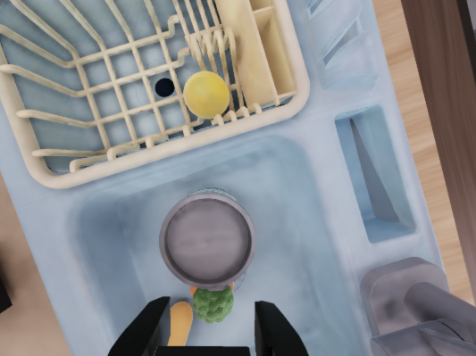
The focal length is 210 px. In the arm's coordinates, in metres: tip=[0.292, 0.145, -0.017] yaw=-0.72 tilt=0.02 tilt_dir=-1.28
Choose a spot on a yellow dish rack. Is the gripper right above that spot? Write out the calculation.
Yellow dish rack: at (277, 68)
Where the gripper would land: (213, 290)
Offset right in the image ≈ 0.048 m
Offset up in the image ≈ 0.163 m
Image right, in the arm's axes = (cos(yaw), sin(yaw)) = (cos(-0.72), sin(-0.72)) = (0.752, -0.659)
Image up, in the arm's axes = (-sin(yaw), cos(yaw)) = (0.659, 0.752)
Move = offset right × image right + offset up × image up = 0.048 × (0.752, -0.659) + 0.163 × (0.659, 0.752) = (0.144, 0.091) m
New position = tip + move = (0.292, 0.145) + (0.144, 0.091) = (0.436, 0.236) m
Length of the move = √(0.144² + 0.091²) = 0.170 m
Lined up (within 0.02 m)? 0.170 ≥ 0.02, so no
